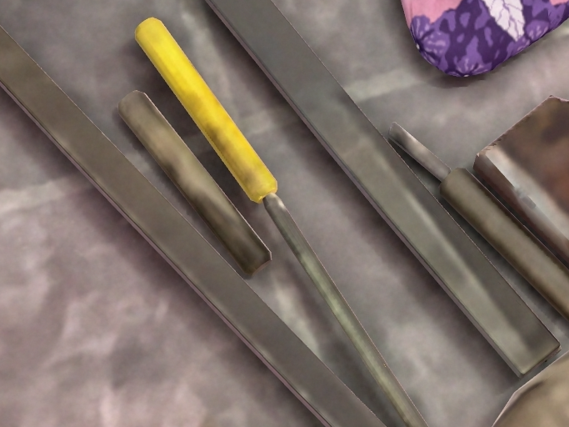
the short brown rod at pixel (257, 253) overall length ... 76 millimeters
measured depth of the yellow handled screwdriver ... 788 millimeters
estimated width of the short brown rod at pixel (257, 253) ... 11 millimeters
real distance the short brown rod at pixel (257, 253) to the yellow handled screwdriver at pixel (242, 170) ... 29 millimeters
